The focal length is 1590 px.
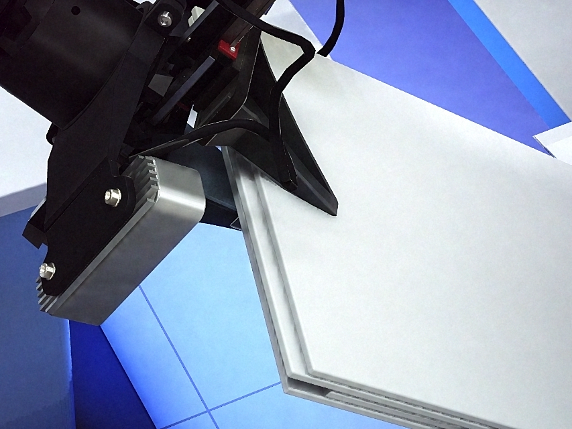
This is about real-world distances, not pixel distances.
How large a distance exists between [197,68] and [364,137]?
0.130 metres

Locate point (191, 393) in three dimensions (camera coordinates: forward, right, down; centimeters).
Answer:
(174.6, -10.4, 19.6)

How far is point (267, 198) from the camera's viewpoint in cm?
63.3

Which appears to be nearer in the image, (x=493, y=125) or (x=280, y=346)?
(x=280, y=346)

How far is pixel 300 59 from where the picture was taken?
550mm

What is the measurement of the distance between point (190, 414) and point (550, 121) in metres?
0.783

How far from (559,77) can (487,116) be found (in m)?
0.991

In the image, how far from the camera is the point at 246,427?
1724 millimetres

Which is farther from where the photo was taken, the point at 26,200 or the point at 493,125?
the point at 493,125

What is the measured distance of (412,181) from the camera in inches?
28.26

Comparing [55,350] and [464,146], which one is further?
[55,350]

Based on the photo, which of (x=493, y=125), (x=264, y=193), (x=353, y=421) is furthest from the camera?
(x=493, y=125)

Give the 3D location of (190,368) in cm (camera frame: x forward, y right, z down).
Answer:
(176.7, -10.6, 17.1)

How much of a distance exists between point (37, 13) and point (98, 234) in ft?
0.310

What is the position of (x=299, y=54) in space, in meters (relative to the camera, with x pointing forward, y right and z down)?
(0.727, 0.006, -0.073)

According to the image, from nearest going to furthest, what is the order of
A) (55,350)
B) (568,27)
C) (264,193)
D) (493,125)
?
(264,193) → (568,27) → (55,350) → (493,125)

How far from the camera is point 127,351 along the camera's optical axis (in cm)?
177.5

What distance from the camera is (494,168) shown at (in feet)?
2.557

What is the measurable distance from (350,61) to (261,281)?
1.488m

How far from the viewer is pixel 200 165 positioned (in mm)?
657

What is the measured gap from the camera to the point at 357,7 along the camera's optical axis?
7.055 ft

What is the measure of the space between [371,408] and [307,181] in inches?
3.84

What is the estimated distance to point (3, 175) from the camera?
961 millimetres
